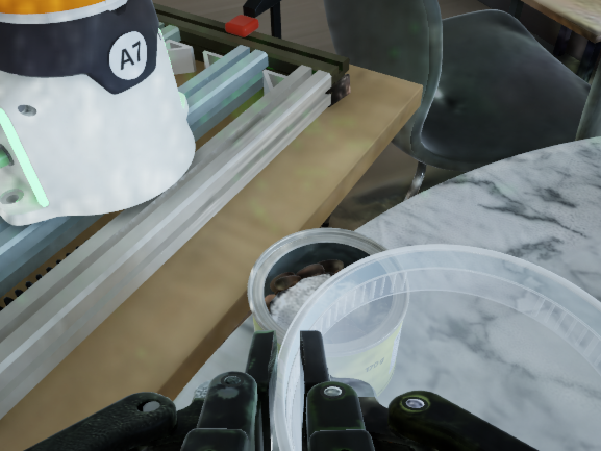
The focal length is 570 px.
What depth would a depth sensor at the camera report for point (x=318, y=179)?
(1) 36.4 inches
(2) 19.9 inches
2

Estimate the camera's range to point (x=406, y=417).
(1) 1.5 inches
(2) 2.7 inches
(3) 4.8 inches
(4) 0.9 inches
3

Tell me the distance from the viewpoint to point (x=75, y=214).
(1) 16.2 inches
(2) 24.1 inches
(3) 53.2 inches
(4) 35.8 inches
1

